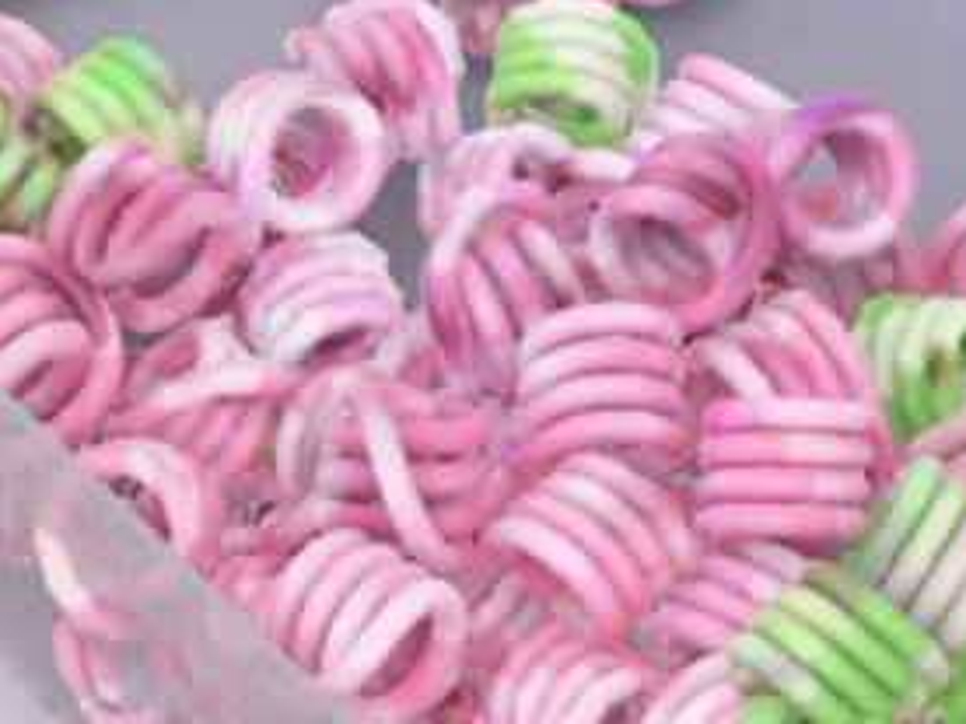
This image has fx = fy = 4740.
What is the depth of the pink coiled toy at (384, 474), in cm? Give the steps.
Real size ~ 3.2 cm
Opposite edges: (322, 465), (482, 488)
Size in the image = sqrt((482 - 322)**2 + (488 - 465)**2) = 162 px
Distance = focal length * real size / size in the image = 4740 * 3.2 / 162 = 93.6 cm
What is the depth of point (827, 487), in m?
0.94
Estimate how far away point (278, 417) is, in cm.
103.9
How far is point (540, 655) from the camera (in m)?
0.95
